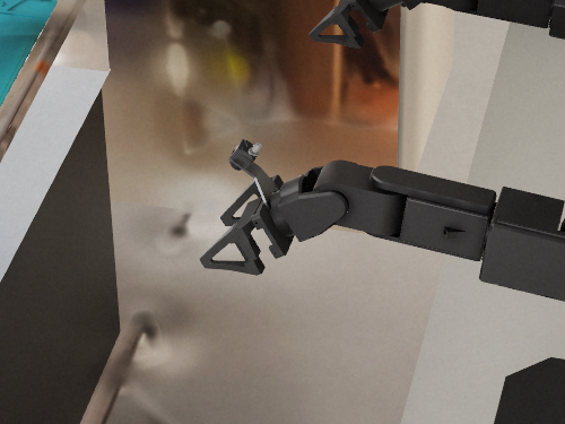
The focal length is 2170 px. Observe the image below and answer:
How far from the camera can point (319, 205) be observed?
2.577 m

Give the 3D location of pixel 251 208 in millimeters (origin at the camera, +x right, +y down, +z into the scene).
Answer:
(-38, -4, 2616)

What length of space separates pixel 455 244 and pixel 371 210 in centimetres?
10.8

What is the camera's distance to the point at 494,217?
99.35 inches

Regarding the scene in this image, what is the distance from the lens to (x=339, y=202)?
2569 mm

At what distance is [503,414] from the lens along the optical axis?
331.5 centimetres

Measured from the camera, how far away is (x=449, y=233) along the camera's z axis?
2552 mm

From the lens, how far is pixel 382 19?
3051 millimetres

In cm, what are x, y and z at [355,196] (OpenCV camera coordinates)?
(8.6, -1.9, 257.1)

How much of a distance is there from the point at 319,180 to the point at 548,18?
1.799 ft

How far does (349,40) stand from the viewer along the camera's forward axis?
9.968 feet

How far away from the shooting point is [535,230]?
8.221 ft

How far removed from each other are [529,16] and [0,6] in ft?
2.619

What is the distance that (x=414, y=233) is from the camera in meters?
2.577

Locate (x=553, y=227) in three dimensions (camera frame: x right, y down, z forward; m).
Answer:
(0.314, 0.018, 2.512)

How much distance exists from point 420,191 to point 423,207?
1.9 cm
